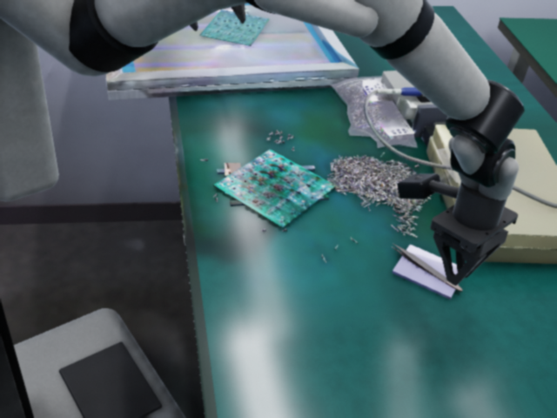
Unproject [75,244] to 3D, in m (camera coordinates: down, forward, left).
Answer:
(0.108, 2.027, 0.623)

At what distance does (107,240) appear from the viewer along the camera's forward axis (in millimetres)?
2050

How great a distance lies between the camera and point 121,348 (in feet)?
4.903

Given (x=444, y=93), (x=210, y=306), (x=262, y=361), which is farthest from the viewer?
(x=210, y=306)

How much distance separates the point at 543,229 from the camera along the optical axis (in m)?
0.997

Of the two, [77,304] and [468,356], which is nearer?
[468,356]

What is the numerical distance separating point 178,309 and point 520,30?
1.176m

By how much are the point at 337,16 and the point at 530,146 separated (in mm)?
739

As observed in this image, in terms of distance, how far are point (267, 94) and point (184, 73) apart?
6.82 inches

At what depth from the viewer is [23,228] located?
2.059 meters

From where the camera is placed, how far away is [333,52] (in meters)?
1.427

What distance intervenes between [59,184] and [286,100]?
96.4 cm

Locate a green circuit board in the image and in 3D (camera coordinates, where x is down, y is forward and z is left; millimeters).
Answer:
(286, 195), at (-22, 1095, -14)

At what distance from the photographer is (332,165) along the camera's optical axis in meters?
1.176

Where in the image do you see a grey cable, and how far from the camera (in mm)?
(372, 125), 1193 mm

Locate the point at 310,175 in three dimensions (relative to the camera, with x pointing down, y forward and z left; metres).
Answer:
(-0.058, 1.142, -0.055)

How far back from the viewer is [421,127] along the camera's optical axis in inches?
49.44

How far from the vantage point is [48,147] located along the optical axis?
88.3 centimetres

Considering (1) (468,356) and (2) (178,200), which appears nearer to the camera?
(1) (468,356)

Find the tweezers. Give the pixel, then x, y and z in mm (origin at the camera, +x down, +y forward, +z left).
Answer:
(435, 273), at (95, 980, -233)
